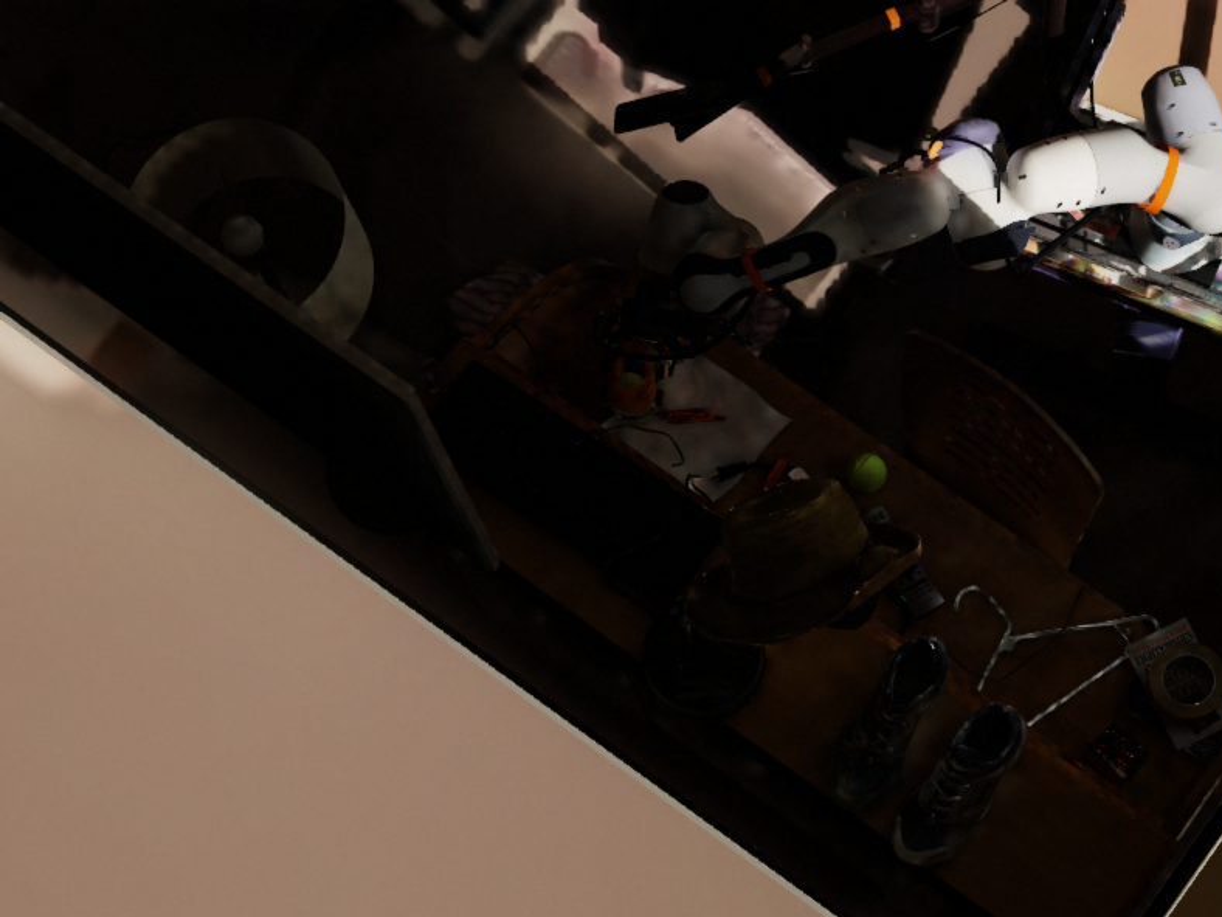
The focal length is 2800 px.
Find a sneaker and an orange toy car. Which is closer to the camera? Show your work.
Sneaker: at (880, 756), depth ~ 378.7 cm
Orange toy car: at (621, 390), depth ~ 437.0 cm
Compare the depths: 378.7 < 437.0
Answer: sneaker
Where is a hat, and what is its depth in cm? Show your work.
Location: (804, 532)
Opposite edges: (688, 620), (860, 517)
Apparent size = sqrt((860 - 688)**2 + (620 - 517)**2) = 200 px
Real size ~ 25.9 cm
Distance from the camera = focal length * real size / apparent size = 2800 * 25.9 / 200 = 362.6 cm
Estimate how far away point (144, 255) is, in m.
3.382
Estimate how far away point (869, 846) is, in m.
4.386
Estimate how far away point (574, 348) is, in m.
4.428
